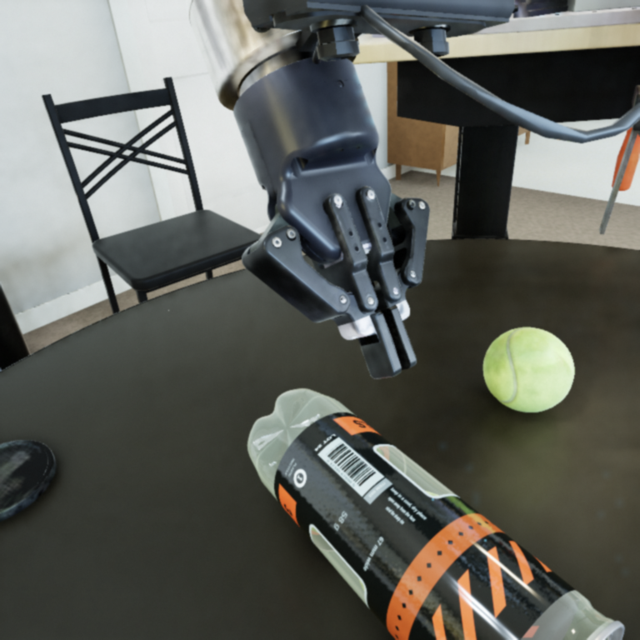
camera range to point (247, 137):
28.7cm
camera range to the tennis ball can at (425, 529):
24.4cm
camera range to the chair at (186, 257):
150.7cm
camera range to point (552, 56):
63.2cm
